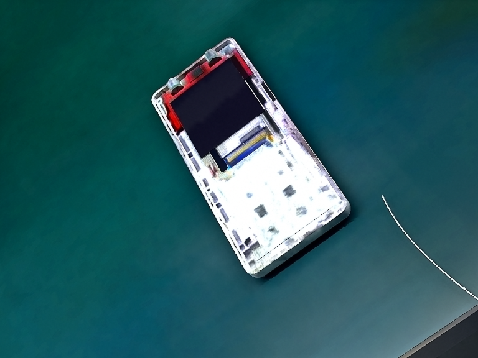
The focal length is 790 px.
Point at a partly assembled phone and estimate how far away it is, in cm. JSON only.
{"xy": [246, 122], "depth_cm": 41.0}
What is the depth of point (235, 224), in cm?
38.8
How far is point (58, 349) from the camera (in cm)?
41.3
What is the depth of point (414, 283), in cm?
34.4
